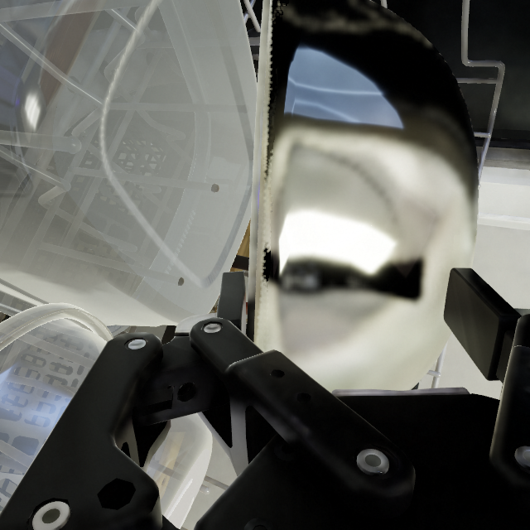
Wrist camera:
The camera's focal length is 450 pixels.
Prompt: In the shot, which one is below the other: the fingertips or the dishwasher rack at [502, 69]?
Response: the fingertips

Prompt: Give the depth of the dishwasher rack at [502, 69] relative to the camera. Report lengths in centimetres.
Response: 36.0 cm

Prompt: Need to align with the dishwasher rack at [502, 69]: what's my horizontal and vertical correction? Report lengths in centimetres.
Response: right by 16.2 cm / up by 7.6 cm

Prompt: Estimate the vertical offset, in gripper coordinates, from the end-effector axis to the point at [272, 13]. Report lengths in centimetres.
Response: up by 9.2 cm

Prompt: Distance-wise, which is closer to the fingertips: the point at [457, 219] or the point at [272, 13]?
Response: the point at [457, 219]

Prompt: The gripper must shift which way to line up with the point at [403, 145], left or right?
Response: right

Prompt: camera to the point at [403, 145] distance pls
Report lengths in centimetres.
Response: 15.9 cm

